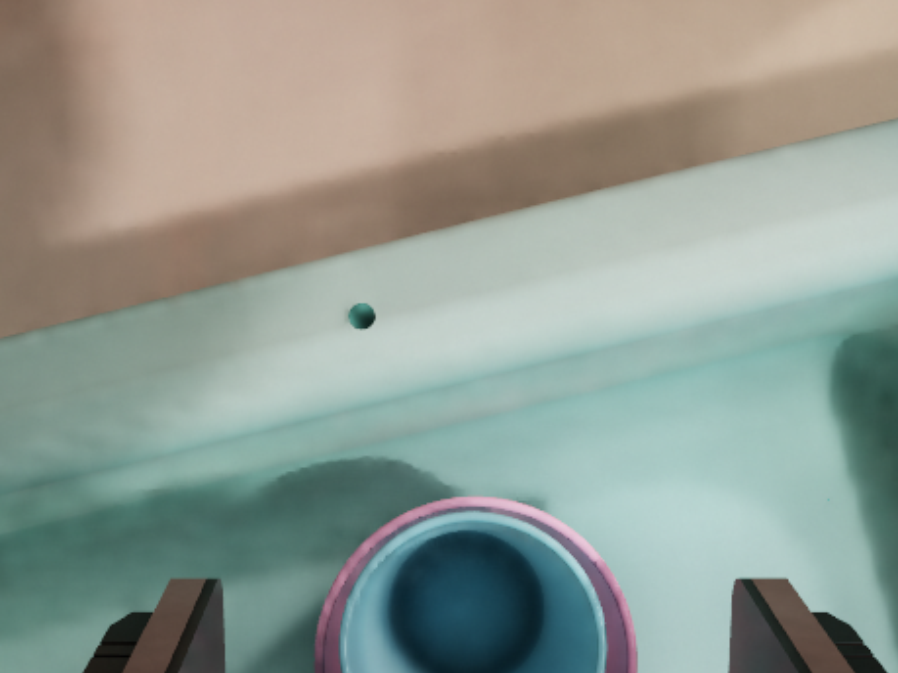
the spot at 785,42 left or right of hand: right
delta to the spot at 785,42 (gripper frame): right: 7.3 cm, up: 8.6 cm and forward: 13.3 cm
